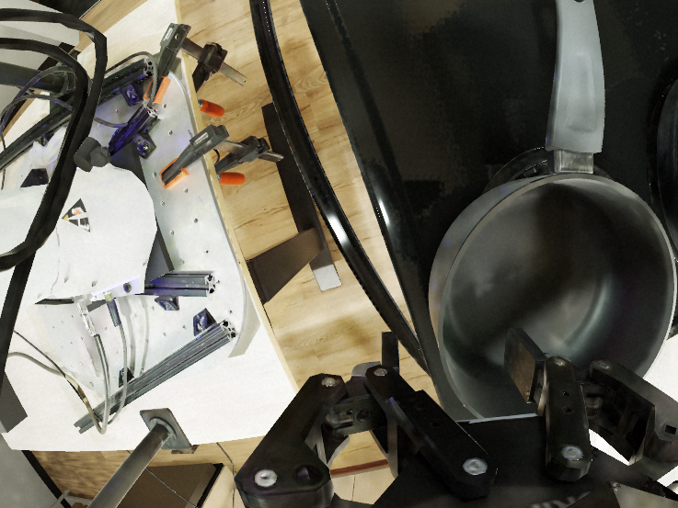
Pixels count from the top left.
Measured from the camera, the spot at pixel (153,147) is 38.5 cm away.
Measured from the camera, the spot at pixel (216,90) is 117.2 cm away.
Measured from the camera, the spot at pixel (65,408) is 52.6 cm away.
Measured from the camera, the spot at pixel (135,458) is 38.1 cm away.
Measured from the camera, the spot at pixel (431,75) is 24.9 cm away.
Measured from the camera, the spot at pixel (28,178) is 39.3 cm away.
